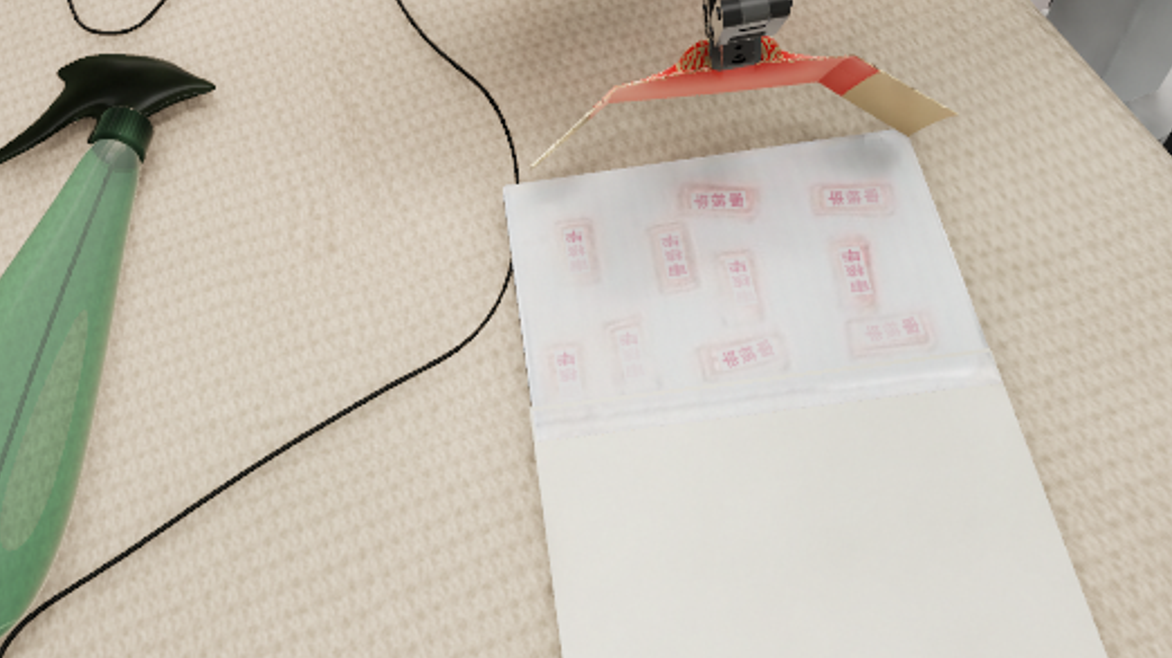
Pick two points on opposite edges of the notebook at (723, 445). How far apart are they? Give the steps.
Actual size ≈ 21.5 cm
Edge pixels: (536, 470), (1012, 407)
Size in pixels = √((1012 − 536)² + (470 − 407)²) = 480 px
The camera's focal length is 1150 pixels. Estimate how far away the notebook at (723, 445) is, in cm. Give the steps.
Depth = focal length × actual size / size in pixels = 1150 × 21.5 / 480 = 51.5 cm
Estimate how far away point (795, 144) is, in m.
0.61
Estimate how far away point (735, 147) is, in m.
0.62
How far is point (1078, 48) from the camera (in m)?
0.99
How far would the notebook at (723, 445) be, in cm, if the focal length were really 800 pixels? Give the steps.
Depth = focal length × actual size / size in pixels = 800 × 21.5 / 480 = 35.8 cm
